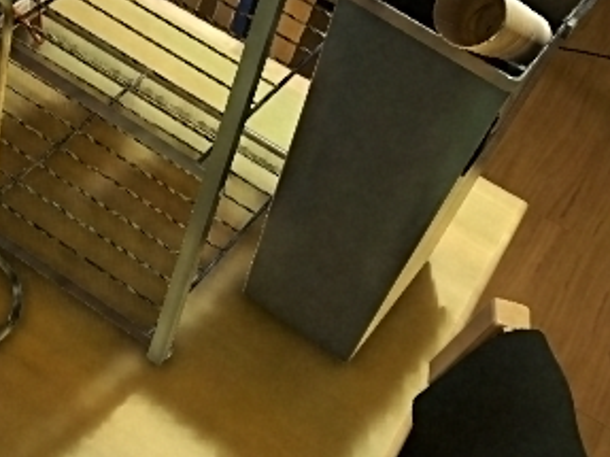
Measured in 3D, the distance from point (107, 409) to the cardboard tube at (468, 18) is 415 millimeters.
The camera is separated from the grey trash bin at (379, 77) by 802 millimeters.
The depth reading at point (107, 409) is 898 millimeters.
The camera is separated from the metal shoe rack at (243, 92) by 734 millimeters.
